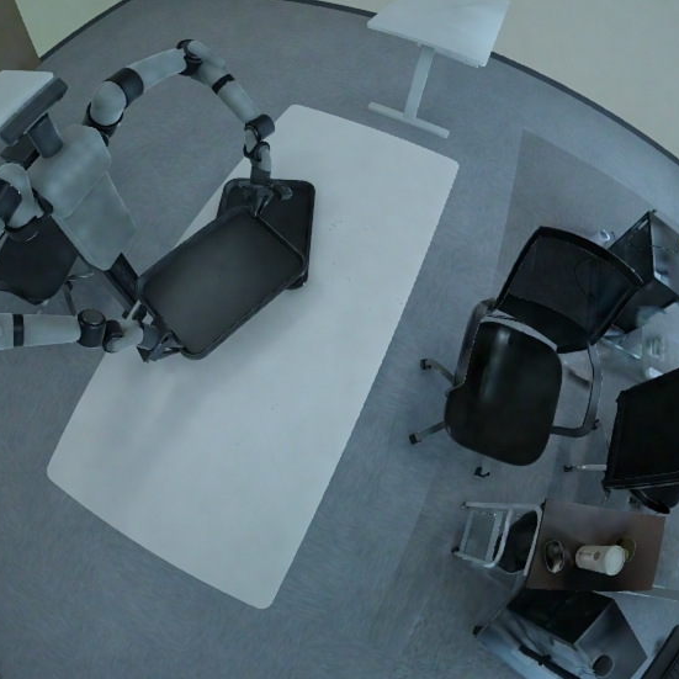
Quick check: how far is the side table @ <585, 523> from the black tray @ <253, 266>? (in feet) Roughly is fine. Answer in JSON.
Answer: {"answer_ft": 4}
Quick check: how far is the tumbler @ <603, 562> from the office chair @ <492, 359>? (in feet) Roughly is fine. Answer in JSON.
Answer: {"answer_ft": 3}
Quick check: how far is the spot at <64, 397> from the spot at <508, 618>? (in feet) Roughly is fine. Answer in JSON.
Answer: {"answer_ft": 8}
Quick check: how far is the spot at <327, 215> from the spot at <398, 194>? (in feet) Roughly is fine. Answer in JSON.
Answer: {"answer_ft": 1}
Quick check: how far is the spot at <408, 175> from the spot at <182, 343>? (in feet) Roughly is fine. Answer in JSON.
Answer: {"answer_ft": 3}
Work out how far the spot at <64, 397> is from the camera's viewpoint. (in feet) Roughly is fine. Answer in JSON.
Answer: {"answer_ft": 5}
